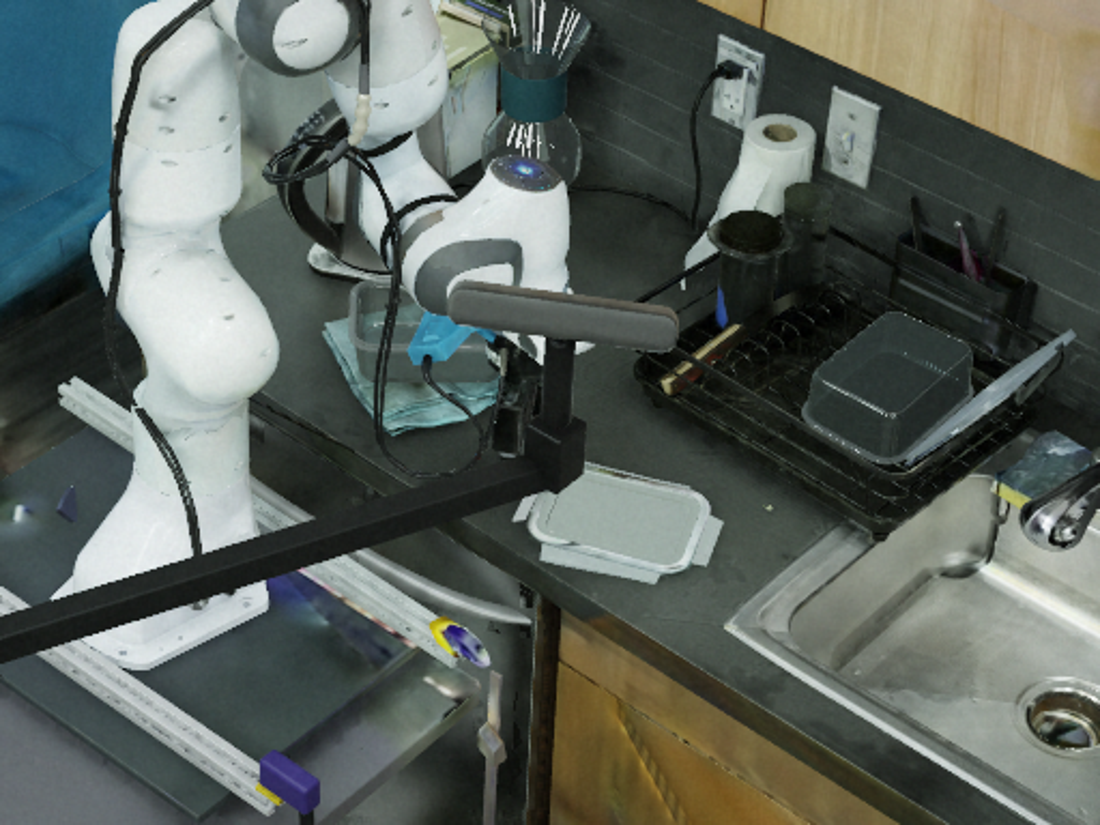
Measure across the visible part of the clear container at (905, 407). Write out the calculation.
Physical size: about 13.3 cm
Opposite edges: (849, 341), (930, 433)
Apparent size = sqrt((930 - 849)^2 + (433 - 341)^2) = 123 px
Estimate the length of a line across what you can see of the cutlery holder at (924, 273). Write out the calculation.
Physical size: about 9.4 cm
Opposite edges: (937, 323), (974, 249)
Apparent size = sqrt((974 - 937)^2 + (323 - 249)^2) = 83 px
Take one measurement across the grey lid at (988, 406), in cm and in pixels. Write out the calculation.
Physical size: about 19.6 cm
Opposite edges: (909, 466), (1061, 352)
Apparent size = sqrt((1061 - 909)^2 + (466 - 352)^2) = 190 px
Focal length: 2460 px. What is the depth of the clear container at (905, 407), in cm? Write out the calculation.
Distance = focal length * physical size / apparent size = 2460 * 13.3 / 123 = 266.0 cm
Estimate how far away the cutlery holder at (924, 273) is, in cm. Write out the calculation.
Distance = focal length * physical size / apparent size = 2460 * 9.4 / 83 = 278.6 cm
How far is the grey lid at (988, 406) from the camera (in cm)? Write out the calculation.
Distance = focal length * physical size / apparent size = 2460 * 19.6 / 190 = 253.8 cm
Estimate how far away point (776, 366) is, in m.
2.810
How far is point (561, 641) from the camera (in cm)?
264.2
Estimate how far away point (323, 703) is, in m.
2.330
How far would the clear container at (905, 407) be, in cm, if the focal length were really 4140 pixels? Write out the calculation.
Distance = focal length * physical size / apparent size = 4140 * 13.3 / 123 = 447.7 cm
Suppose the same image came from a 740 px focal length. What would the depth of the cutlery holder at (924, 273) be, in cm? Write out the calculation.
Distance = focal length * physical size / apparent size = 740 * 9.4 / 83 = 83.8 cm
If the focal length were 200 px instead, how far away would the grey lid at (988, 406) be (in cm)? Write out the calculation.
Distance = focal length * physical size / apparent size = 200 * 19.6 / 190 = 20.6 cm
